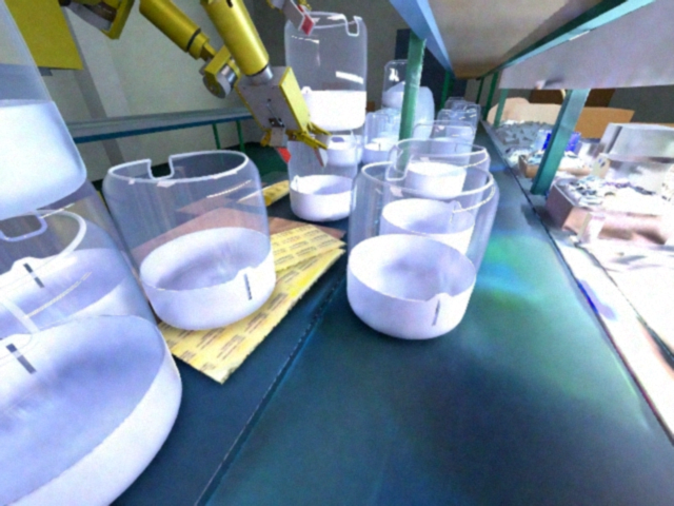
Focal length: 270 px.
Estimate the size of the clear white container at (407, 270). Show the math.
Actual size ≈ 24.9 cm
Opposite edges: (413, 339), (427, 160)
Size in the image = √((427 − 413)² + (339 − 160)²) = 180 px
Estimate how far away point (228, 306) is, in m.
0.35
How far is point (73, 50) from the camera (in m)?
0.57
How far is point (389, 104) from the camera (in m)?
1.39
